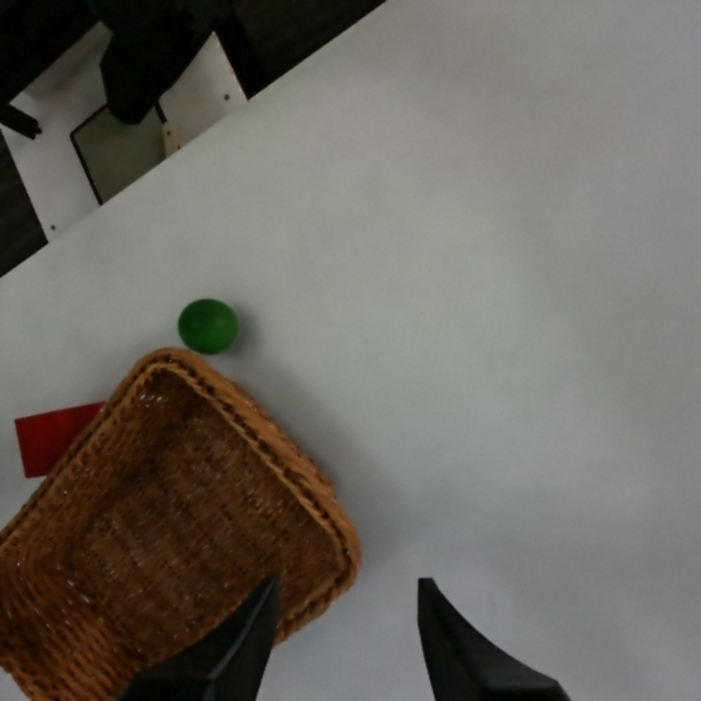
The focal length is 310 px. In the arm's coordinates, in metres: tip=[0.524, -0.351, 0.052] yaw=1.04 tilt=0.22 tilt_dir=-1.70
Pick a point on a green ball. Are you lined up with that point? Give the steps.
Green ball: at (208, 325)
Spot straight below the gripper: (376, 492)
Error right in the picture ~ -0.116 m
Error up in the picture ~ 0.130 m
Picture right, in the arm's axes = (cos(yaw), sin(yaw)) = (cos(1.04), sin(1.04)) = (0.506, 0.862)
Picture up, in the arm's axes = (-sin(yaw), cos(yaw)) = (-0.862, 0.506)
Move = error right * picture right + error up * picture up = -0.116 * (0.506, 0.862) + 0.130 * (-0.862, 0.506) = (-0.171, -0.034) m
Target = tip + move = (0.524, -0.351) + (-0.171, -0.034) = (0.353, -0.385) m
Distance to move = sqrt((-0.171)**2 + (-0.034)**2) = 0.174 m
Lined up (within 0.02 m)? 0.174 >= 0.02, so no
